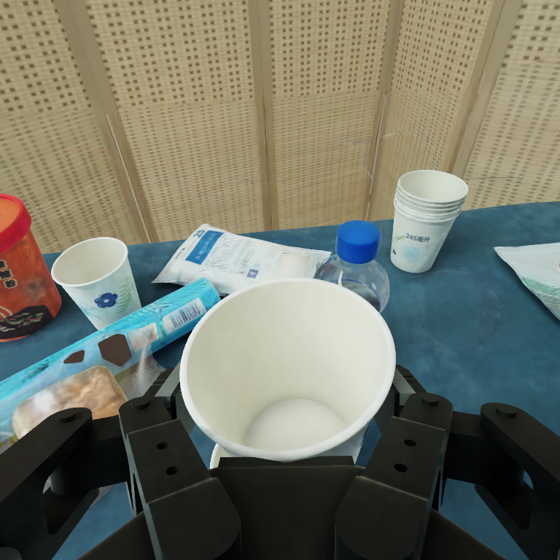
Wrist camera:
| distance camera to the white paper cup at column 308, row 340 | 16.7 cm |
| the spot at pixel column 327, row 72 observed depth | 124.0 cm |
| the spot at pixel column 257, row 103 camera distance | 121.2 cm |
